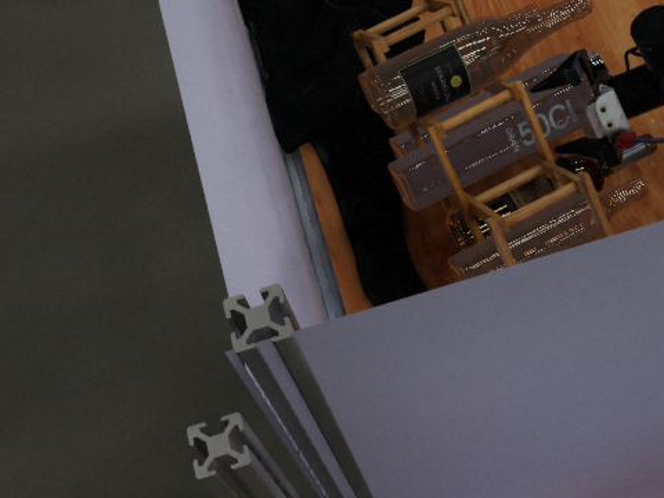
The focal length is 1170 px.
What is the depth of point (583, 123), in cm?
138.3
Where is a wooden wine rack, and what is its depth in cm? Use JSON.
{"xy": [562, 181], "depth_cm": 141.3}
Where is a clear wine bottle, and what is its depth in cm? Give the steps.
Pixel: (458, 51)
Endpoints: (469, 23), (495, 80)
Size in pixels = √((495 - 469)² + (80 - 23)²) = 63 px
Real size ≈ 7.7 cm
Depth = focal length · real size / size in pixels = 1170 · 7.7 / 63 = 143.0 cm
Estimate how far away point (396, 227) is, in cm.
162.6
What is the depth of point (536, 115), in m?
1.444
